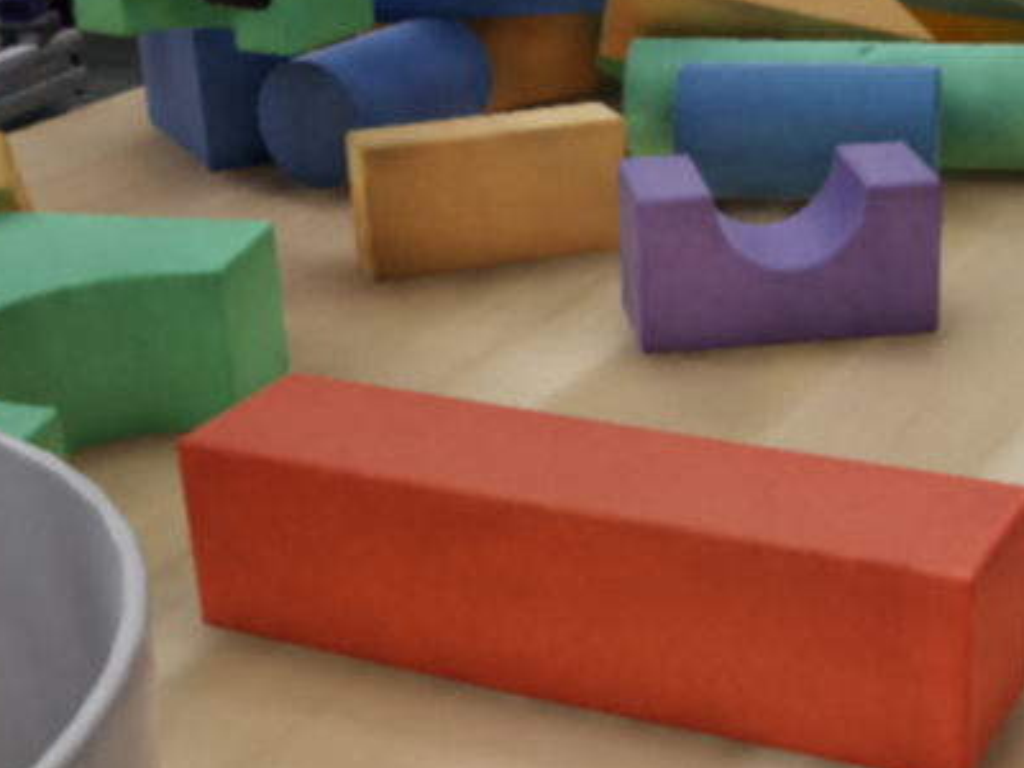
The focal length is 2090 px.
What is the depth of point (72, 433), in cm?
46.1
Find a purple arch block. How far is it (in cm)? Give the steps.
Location: (756, 280)
Opposite edges: (619, 257), (941, 237)
Size in pixels = √((941 − 619)² + (257 − 237)²) = 323 px
Real size ≈ 8.0 cm
Distance = focal length × real size / size in pixels = 2090 × 8.0 / 323 = 51.8 cm
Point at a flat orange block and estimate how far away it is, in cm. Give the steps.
Location: (446, 200)
Opposite edges: (481, 115), (499, 265)
Size in pixels = √((499 − 481)² + (265 − 115)²) = 151 px
Real size ≈ 4.1 cm
Distance = focal length × real size / size in pixels = 2090 × 4.1 / 151 = 56.7 cm
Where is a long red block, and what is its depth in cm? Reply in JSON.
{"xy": [838, 605], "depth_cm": 33.0}
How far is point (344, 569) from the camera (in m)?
0.37
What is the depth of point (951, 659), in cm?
32.6
